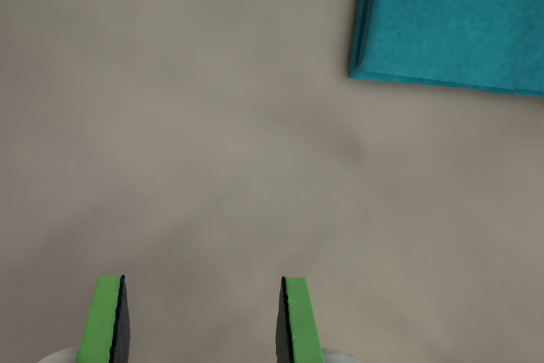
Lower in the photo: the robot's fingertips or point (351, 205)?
The robot's fingertips.

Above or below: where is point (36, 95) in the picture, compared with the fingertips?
Above.

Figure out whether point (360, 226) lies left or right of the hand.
Right.

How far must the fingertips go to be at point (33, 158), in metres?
0.098 metres.

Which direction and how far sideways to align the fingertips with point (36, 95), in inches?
2.4 inches to the left.

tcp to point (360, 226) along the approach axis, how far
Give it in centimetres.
10.2 centimetres.

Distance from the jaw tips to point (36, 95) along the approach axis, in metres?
0.081 metres.

